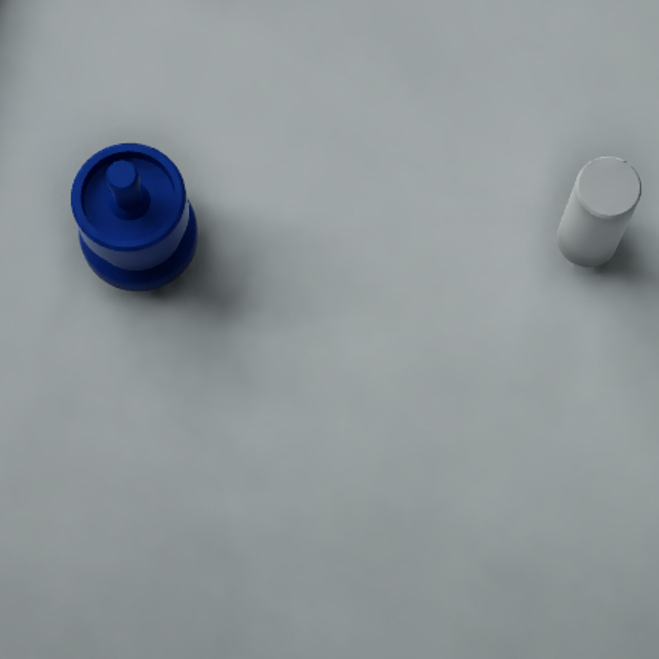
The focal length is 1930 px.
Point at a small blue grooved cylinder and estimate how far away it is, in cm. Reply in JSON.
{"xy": [126, 246], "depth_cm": 22.3}
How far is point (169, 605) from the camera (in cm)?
22.8
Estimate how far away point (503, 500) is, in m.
0.232
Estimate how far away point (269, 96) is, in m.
0.244
